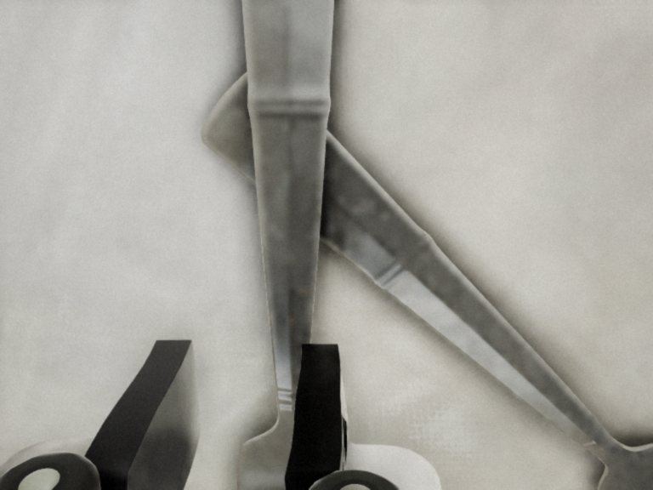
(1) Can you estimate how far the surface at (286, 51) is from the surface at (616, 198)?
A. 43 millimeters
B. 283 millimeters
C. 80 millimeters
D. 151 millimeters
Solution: C
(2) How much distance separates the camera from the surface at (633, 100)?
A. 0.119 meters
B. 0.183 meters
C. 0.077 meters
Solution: A
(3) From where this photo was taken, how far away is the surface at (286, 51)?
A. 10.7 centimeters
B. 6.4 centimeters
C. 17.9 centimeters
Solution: A
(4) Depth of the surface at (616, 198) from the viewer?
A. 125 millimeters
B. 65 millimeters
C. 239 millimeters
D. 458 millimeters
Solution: A
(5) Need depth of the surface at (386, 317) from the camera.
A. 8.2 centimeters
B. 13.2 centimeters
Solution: B
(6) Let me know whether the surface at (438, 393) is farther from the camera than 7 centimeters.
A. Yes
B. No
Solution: A
